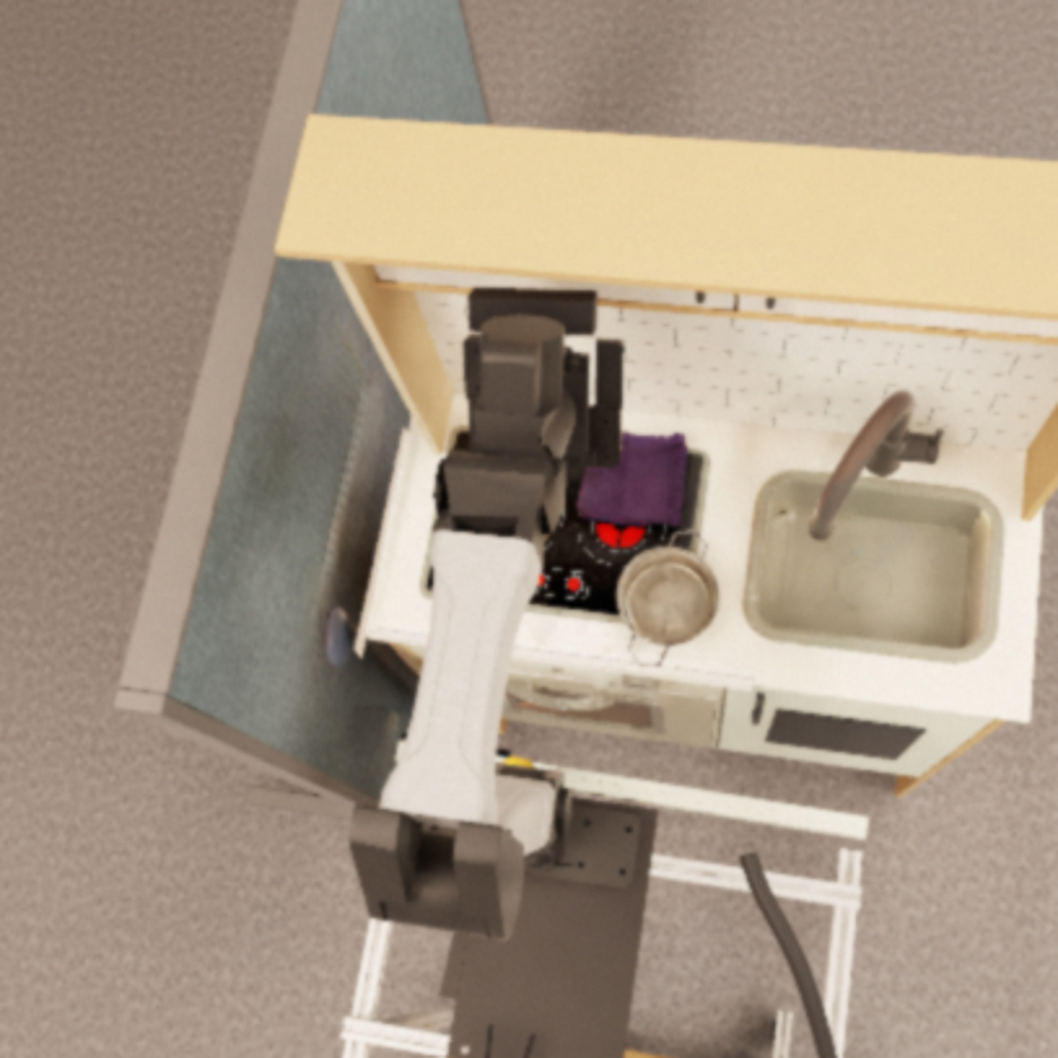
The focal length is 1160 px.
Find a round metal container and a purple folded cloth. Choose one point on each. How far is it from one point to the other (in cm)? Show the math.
Round metal container: pixel (654, 582), depth ≈ 117.2 cm
Purple folded cloth: pixel (654, 457), depth ≈ 118.9 cm
Difference in the image plane ≈ 12.8 cm
Depth difference = 118.9 - 117.2 = 1.7 cm
Distance = √(difference in the image plane² + depth difference²) = √(12.8² + 1.7²) = 12.9 cm
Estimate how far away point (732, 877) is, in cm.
109.4
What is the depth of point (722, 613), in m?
1.161
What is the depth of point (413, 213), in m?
0.818
